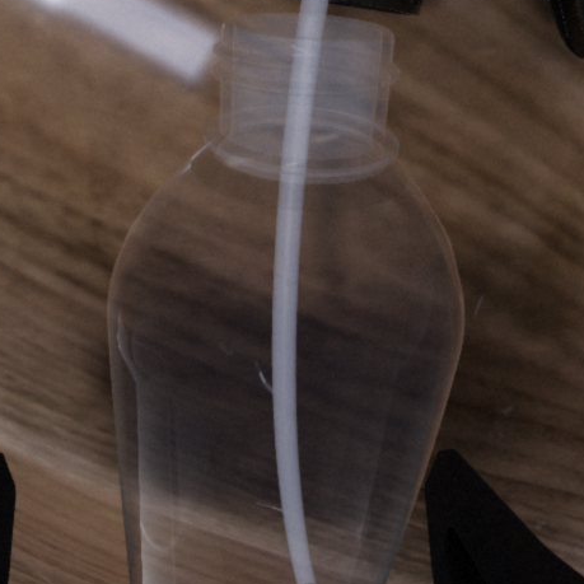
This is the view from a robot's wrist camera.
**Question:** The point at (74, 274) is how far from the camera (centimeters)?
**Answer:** 14.0 cm.

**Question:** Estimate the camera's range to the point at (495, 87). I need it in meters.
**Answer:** 0.128 m.

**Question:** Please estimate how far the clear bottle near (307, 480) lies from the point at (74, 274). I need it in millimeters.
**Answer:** 75 mm.

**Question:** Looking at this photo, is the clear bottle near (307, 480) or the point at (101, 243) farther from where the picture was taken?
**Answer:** The point at (101, 243).

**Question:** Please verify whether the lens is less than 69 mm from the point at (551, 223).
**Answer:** No.

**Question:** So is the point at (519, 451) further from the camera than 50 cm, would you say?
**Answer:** No.

